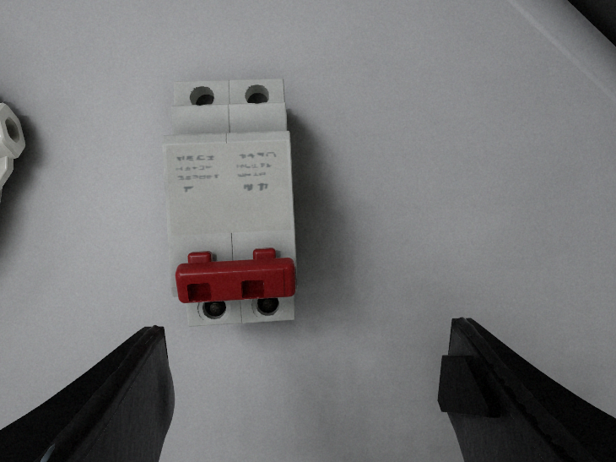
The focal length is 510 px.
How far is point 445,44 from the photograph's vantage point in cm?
20.2

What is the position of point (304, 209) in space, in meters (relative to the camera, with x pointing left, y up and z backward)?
(0.002, 0.008, -0.201)

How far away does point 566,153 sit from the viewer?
0.684 feet

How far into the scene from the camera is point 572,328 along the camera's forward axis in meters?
0.212

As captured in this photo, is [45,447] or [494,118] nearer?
[45,447]

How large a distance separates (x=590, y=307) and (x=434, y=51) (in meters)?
0.123

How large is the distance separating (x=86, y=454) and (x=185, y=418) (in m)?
0.137

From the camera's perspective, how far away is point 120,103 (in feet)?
0.634

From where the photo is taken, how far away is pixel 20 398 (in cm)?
19.5

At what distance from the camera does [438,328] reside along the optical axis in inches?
8.17

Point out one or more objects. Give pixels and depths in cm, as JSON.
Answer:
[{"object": "white circuit breaker", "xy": [243, 122], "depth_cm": 15.1}]

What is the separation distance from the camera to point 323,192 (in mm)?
201

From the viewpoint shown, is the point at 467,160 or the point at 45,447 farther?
the point at 467,160

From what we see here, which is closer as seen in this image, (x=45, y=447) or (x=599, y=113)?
(x=45, y=447)

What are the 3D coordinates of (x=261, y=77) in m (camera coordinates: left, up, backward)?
(0.018, 0.059, -0.197)

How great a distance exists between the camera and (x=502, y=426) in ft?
0.277

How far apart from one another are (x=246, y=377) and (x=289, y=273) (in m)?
0.088

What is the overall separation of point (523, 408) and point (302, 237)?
0.430 feet
